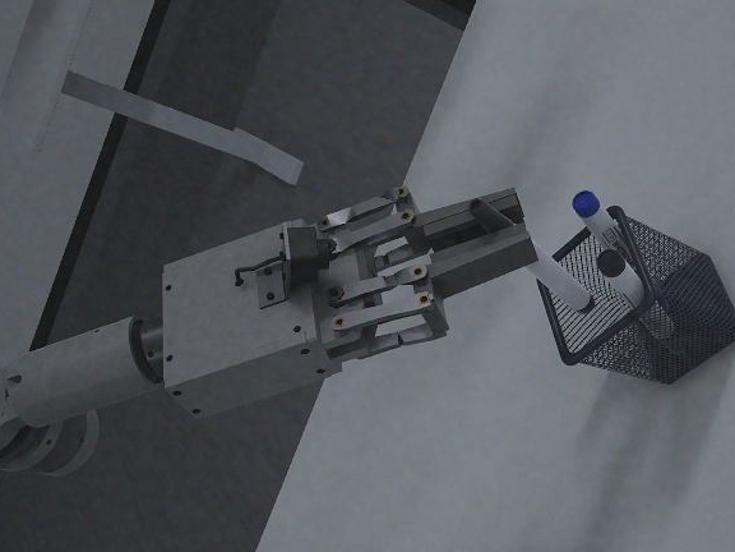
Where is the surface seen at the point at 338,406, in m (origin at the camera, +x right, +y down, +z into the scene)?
(-0.029, 0.133, 0.977)

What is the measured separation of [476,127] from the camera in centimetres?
90.3

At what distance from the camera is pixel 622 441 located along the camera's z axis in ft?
2.172

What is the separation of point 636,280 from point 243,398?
238 mm

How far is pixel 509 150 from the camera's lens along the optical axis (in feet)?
2.795

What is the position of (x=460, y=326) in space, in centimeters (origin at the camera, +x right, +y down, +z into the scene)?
(8.2, 4.5, 84.6)

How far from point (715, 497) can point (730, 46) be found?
0.313m

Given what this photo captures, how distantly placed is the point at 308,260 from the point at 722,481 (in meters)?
0.294

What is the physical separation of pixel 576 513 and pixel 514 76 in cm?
40.1

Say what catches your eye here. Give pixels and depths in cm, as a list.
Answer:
- black mesh pen holder (724,331): 59.4 cm
- white marker (563,281): 57.8 cm

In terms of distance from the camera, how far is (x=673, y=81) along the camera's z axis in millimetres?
710

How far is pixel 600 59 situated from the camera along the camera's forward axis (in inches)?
30.83

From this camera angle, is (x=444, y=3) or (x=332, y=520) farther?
(x=444, y=3)

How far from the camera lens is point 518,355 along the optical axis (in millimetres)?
772

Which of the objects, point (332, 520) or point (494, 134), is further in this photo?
point (332, 520)

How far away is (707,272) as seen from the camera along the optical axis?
2.082 ft

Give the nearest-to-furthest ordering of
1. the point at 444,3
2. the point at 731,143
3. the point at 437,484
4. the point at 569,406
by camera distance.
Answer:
the point at 731,143 → the point at 569,406 → the point at 437,484 → the point at 444,3

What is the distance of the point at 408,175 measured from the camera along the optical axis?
980mm
